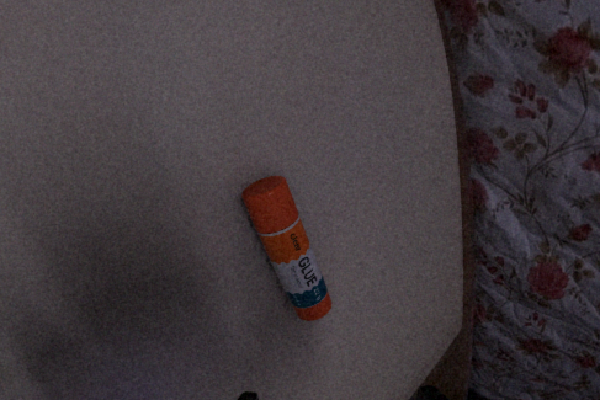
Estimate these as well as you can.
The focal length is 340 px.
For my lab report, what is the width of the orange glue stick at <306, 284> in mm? 27 millimeters.
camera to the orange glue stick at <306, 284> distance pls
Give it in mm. 209 millimeters.
